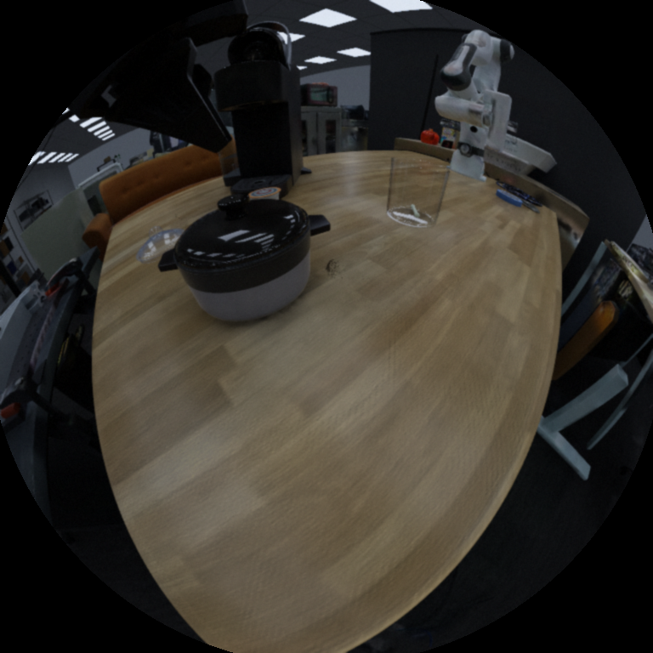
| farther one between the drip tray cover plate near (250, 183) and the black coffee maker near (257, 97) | The drip tray cover plate |
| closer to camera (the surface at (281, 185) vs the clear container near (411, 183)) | The clear container near (411, 183) |
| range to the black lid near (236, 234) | 149 mm |
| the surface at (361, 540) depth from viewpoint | 90 mm |
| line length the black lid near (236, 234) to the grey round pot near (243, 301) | 50 mm |
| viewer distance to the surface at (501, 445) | 118 mm |
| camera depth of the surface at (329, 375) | 161 mm |
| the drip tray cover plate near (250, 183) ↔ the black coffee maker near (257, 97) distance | 182 mm |
